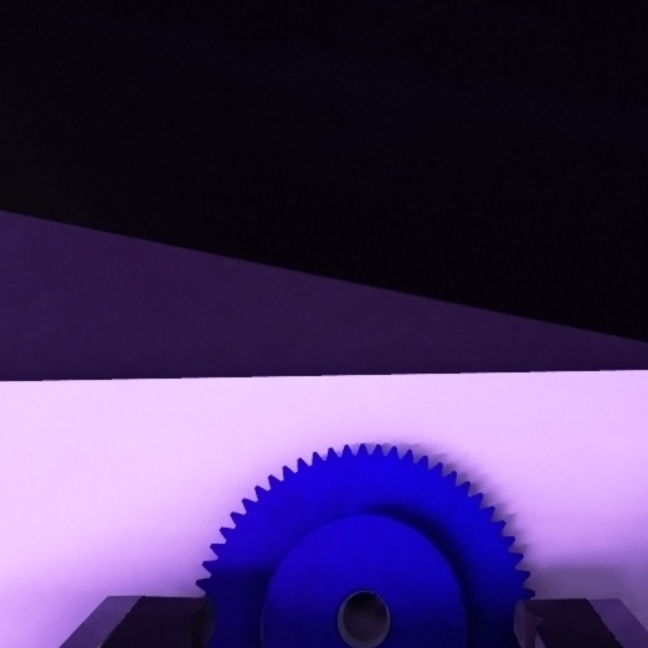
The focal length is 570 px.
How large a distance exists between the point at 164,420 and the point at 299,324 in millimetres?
39

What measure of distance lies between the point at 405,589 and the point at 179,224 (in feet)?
2.708

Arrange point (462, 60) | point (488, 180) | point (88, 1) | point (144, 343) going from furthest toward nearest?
point (488, 180) → point (88, 1) → point (462, 60) → point (144, 343)

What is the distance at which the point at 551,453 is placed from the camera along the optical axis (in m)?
0.119

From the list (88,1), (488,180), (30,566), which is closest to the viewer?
(30,566)

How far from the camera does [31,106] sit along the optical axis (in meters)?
0.710

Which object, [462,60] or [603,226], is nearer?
[462,60]

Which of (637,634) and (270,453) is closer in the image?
(637,634)

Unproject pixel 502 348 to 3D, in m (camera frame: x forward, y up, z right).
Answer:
(0.138, -0.006, 0.045)

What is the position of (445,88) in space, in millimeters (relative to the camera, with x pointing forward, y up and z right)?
(524, 222, 115)

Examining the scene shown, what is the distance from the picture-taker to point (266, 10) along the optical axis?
0.501 m

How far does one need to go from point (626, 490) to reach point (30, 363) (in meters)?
0.141

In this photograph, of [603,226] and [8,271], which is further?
[603,226]

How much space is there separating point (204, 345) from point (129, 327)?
20 mm

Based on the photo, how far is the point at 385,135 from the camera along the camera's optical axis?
0.595 metres

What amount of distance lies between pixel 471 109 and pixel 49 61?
1.471ft

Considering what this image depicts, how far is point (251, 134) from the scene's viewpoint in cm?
64.4

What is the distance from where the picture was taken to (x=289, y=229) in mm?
800

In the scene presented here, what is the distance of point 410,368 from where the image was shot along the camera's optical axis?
13.8cm

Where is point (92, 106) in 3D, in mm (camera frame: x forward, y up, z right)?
(678, 250, -262)

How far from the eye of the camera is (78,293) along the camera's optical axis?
154mm

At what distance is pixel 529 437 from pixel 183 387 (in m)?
0.078

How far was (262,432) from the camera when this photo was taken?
12.7 centimetres
